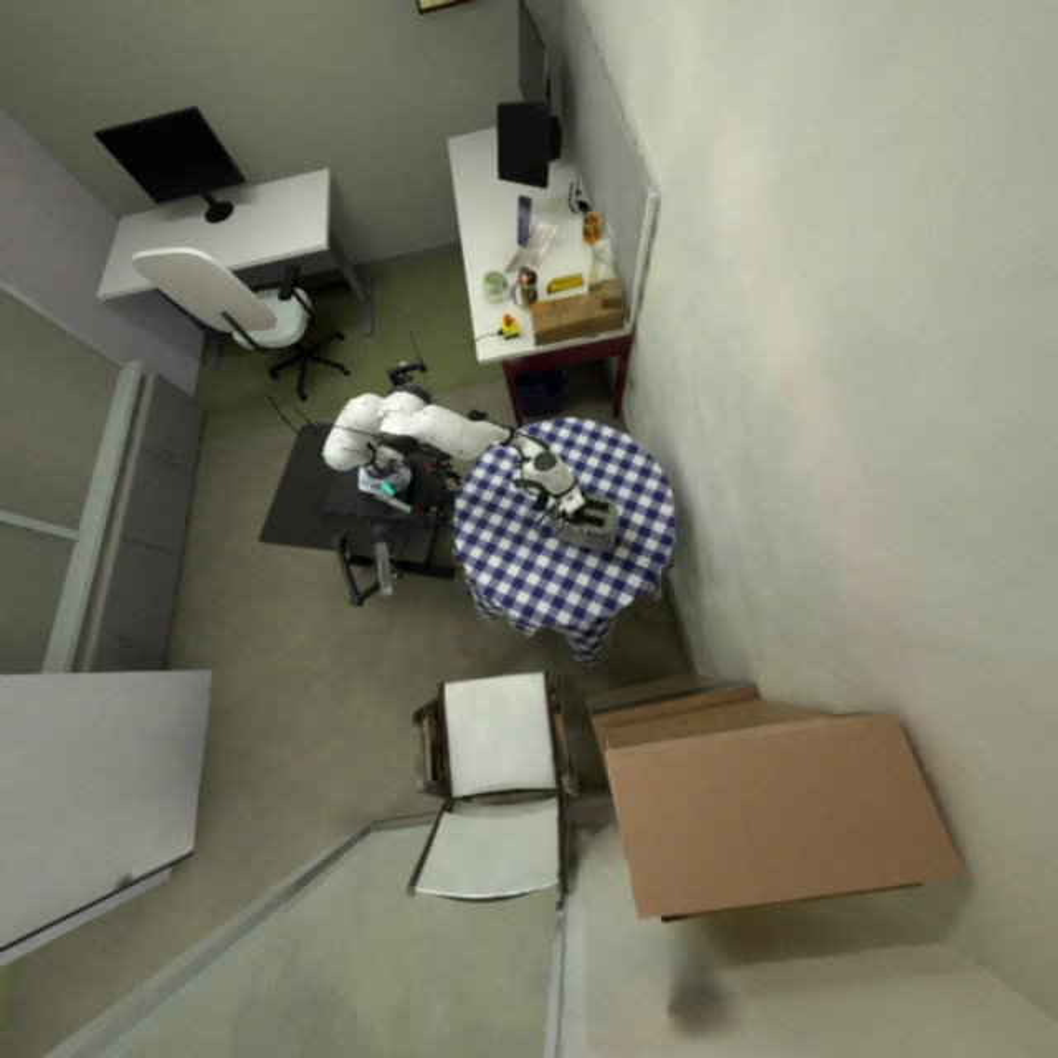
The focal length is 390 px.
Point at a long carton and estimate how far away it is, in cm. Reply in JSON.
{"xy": [552, 319], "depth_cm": 186.2}
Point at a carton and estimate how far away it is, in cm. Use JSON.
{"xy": [805, 824], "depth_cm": 68.7}
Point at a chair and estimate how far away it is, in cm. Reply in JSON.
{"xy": [508, 724], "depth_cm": 155.1}
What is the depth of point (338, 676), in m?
2.241
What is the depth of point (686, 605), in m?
1.914
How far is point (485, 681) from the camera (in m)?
1.599
